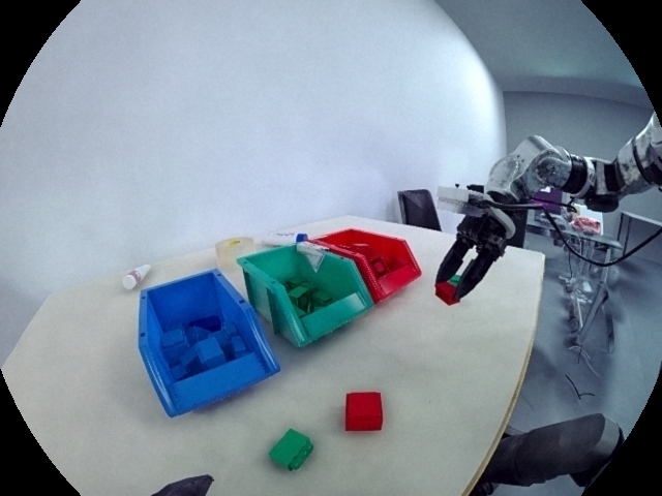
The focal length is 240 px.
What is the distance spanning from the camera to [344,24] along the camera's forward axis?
2.710 feet

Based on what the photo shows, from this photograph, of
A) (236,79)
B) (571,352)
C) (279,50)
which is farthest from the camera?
(571,352)

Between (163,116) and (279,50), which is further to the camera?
(279,50)

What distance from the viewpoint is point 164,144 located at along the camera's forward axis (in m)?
0.549

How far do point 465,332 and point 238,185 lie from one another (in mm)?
743

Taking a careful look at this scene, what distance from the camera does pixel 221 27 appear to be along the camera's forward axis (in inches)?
20.60

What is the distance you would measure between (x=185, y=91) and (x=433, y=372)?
885 mm

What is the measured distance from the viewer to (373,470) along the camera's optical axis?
4.99 inches

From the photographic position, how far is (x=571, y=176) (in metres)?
0.192

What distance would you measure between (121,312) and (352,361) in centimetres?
43.1

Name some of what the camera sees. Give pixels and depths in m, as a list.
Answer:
- green bin (273, 309): 0.293 m
- small green block (290, 445): 0.140 m
- blue bin (157, 300): 0.259 m
- small red block (447, 291): 0.262 m
- blue block (207, 348): 0.193 m

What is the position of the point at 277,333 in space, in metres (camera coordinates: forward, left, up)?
(0.305, 0.071, -0.114)

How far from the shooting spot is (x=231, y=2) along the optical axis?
1.630 ft

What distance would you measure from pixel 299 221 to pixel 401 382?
0.782m

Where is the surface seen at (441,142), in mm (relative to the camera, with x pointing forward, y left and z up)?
(1602, -842, 810)

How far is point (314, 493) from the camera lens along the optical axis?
0.360ft

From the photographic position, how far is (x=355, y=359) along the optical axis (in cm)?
25.6

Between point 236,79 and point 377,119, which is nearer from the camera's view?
point 236,79
